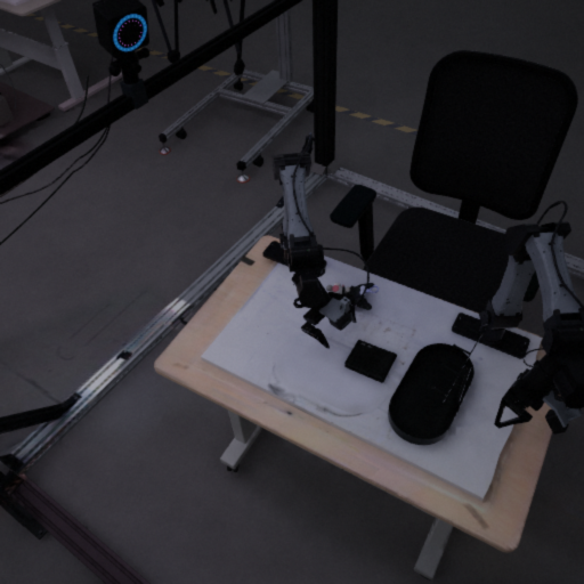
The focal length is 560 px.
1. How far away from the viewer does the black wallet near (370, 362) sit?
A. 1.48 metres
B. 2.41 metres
A
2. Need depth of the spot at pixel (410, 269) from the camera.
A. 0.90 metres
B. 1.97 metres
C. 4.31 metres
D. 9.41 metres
B
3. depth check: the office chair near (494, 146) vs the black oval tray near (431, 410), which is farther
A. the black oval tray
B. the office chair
B
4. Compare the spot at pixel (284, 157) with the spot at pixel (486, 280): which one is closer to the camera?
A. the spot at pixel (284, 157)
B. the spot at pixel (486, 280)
A
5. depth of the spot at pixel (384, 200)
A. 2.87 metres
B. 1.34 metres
A
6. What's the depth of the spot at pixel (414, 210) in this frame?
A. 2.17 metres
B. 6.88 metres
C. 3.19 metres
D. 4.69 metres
A
